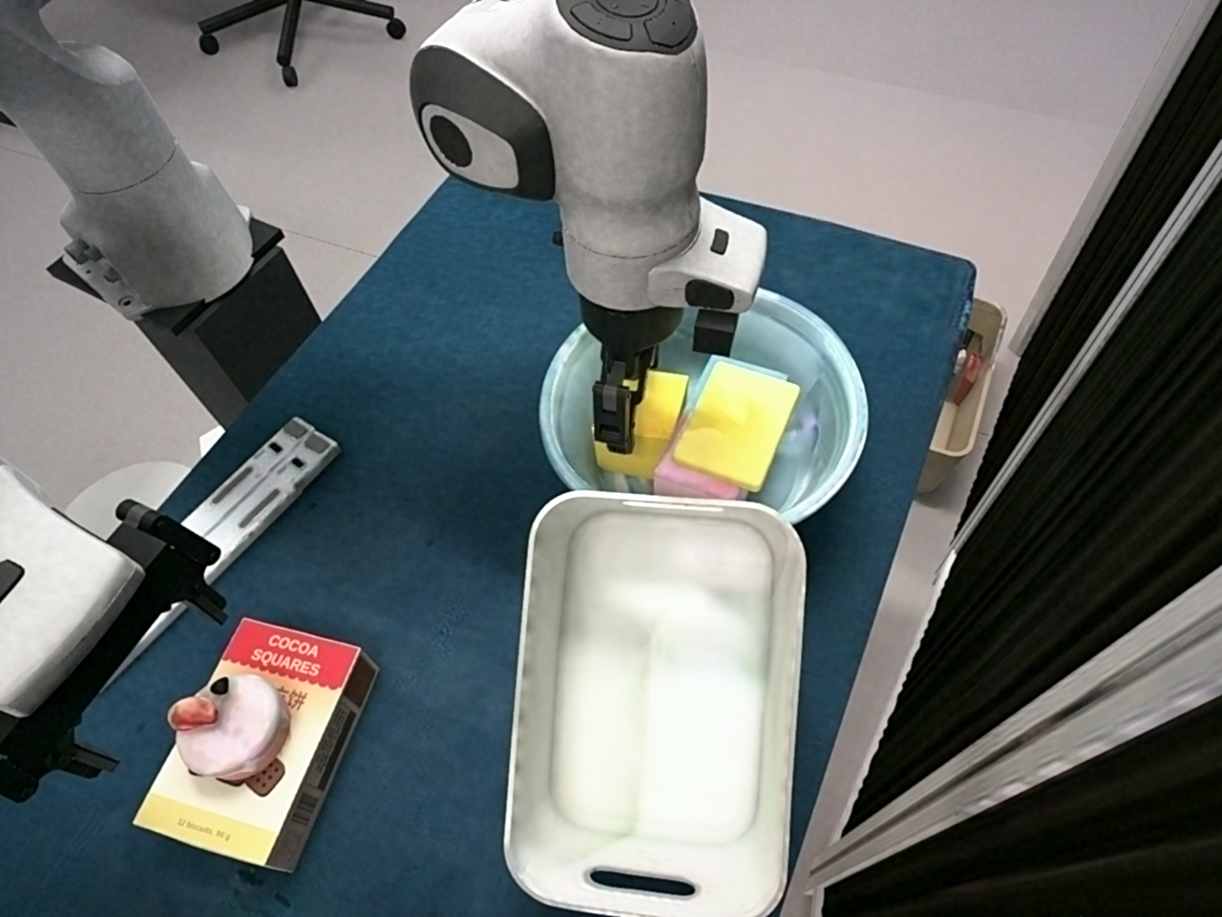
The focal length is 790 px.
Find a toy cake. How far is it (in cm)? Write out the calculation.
Location: (245, 716)
Endpoints: (210, 683), (255, 773)
Size in pixels = √((255 - 210)² + (773 - 683)²) = 101 px
Physical size ≈ 6.8 cm
Depth = focal length × physical size / size in pixels = 790 × 6.8 / 101 = 53.2 cm
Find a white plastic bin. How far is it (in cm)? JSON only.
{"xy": [652, 723], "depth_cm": 55.1}
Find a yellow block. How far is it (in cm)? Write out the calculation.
Location: (753, 414)
Endpoints: (695, 407), (779, 442)
Size in pixels = √((779 - 695)² + (442 - 407)²) = 91 px
Physical size ≈ 7.3 cm
Depth = focal length × physical size / size in pixels = 790 × 7.3 / 91 = 63.4 cm
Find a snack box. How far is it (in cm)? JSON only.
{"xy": [263, 801], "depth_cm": 52.8}
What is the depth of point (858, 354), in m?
0.76
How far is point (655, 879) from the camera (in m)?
0.53
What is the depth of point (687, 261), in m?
0.48
